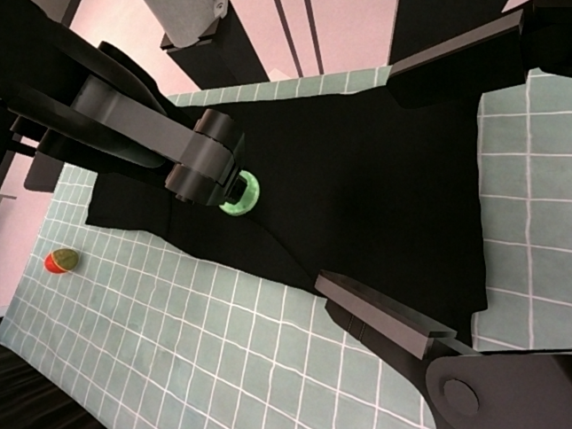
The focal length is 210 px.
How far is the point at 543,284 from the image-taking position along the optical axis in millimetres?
207

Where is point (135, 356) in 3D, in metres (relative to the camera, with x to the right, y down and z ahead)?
(-0.241, 0.222, 0.334)

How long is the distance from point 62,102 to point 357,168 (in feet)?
0.89

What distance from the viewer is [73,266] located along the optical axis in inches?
15.86

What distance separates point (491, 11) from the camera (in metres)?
0.30

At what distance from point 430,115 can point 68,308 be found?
692 mm

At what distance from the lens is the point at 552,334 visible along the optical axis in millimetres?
201

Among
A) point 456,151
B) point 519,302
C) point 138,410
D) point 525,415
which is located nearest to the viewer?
point 525,415

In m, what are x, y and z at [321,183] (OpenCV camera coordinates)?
(0.046, -0.044, 0.282)

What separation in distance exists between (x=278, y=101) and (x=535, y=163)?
0.32 metres

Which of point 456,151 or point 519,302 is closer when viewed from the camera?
point 519,302

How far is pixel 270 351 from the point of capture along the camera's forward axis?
0.27 metres

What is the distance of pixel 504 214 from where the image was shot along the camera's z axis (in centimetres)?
22.3

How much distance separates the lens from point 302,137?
304 millimetres

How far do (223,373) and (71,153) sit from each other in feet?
1.05

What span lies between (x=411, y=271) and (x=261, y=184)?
0.711 ft

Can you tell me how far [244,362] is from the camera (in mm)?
280

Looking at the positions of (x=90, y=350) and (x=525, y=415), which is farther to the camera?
(x=90, y=350)

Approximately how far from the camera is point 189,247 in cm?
31.7

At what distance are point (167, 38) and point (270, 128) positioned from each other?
0.42 m

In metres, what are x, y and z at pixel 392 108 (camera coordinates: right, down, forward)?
(0.136, -0.140, 0.268)

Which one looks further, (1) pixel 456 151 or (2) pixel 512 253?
(1) pixel 456 151

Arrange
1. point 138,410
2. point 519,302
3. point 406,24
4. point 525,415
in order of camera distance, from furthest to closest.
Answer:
point 406,24
point 138,410
point 519,302
point 525,415
